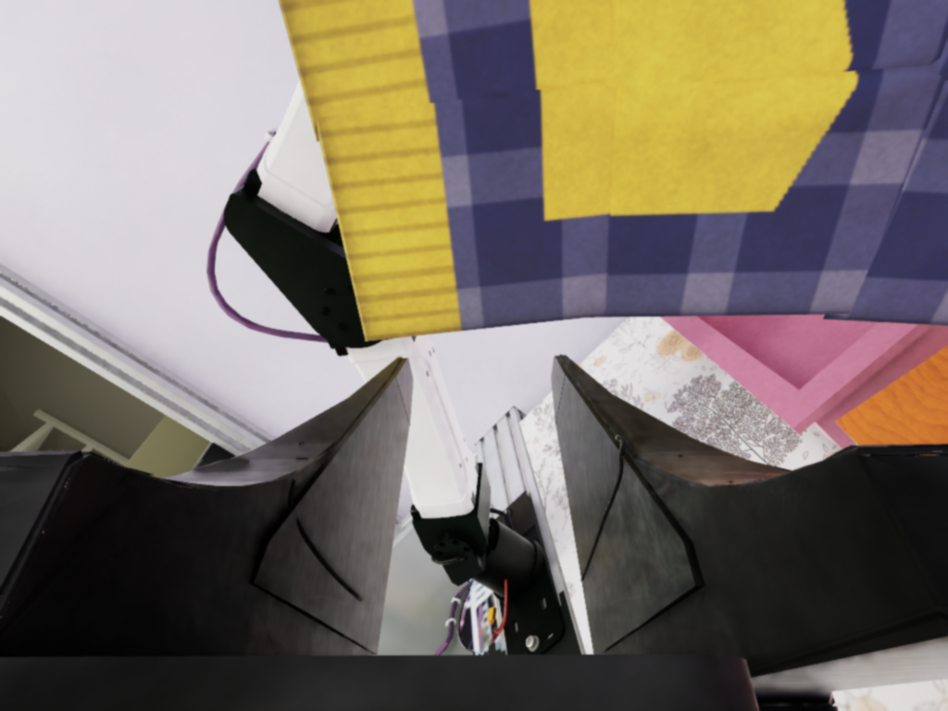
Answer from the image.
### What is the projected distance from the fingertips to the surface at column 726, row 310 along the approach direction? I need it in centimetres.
2.8

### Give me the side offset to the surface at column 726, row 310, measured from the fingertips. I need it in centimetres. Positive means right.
+8.0

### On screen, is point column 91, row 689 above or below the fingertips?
below

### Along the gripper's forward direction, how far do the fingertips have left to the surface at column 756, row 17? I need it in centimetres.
6.1

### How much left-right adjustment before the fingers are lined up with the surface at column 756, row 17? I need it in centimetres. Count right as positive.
+6.8

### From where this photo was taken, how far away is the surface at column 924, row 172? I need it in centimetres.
14.8

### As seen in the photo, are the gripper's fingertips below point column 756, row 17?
yes

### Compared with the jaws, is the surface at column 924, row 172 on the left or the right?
right

